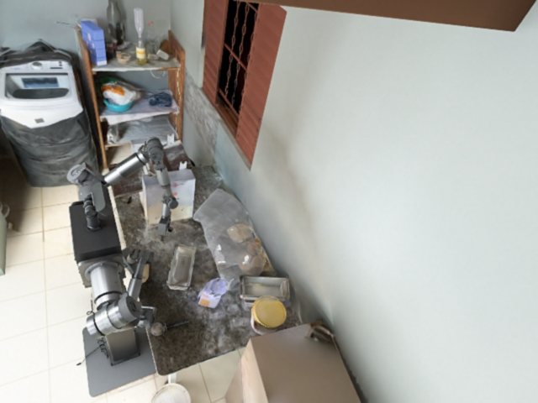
Let me check the distance from the washing machine at <60, 139> to the lilac white bag at <206, 298>.
Options: 2.13 m | 4.47 m | 1.01 m | 9.41 m
Answer: 2.13 m
Between the large clear plastic bag at <235, 251> and the red brown window shutter at <259, 76>, how far is it?
Options: 0.62 m | 1.09 m | 0.20 m | 0.36 m
Answer: 1.09 m
In this image, is the grey metal loaf pan at <183, 271> narrower than 0.058 m?
Options: No | Yes
Answer: No
Give me the range from the camera to the large clear plastic bag at <235, 251>.
Options: 2.09 m | 1.41 m
Answer: 2.09 m
